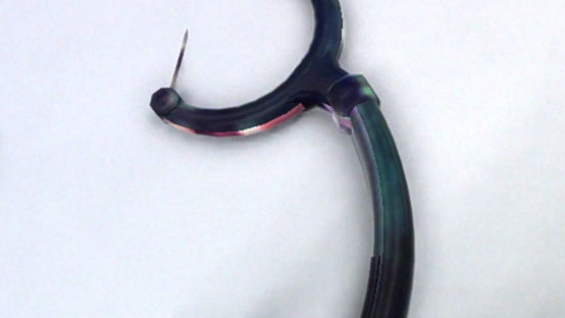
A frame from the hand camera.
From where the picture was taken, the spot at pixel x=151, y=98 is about 22 centimeters away.
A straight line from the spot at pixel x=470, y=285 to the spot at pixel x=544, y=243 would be 3 centimeters long.
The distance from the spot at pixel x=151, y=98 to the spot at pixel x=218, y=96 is 2 centimeters.
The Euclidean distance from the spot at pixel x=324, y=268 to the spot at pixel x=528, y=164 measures 7 centimeters.
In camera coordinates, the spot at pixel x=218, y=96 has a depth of 22 centimeters.
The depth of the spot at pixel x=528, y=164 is 21 centimeters.
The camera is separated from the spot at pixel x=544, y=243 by 20 centimeters.
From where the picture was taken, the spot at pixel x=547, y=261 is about 20 centimeters away.
